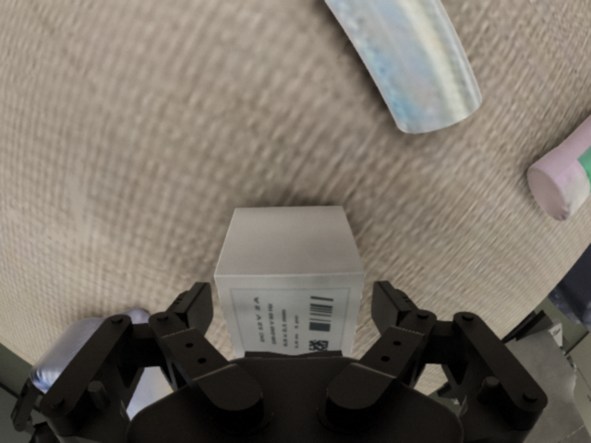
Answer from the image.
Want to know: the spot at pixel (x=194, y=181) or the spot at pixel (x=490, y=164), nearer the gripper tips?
the spot at pixel (x=194, y=181)
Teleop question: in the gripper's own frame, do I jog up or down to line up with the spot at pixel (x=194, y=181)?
up
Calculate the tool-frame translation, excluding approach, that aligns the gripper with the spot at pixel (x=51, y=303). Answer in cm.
23.8 centimeters to the left, 5.0 centimeters down
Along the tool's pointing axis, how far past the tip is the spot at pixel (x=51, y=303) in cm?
around 4.9 centimeters
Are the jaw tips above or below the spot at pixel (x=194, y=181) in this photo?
below
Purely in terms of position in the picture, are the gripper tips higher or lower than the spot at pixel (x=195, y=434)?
higher
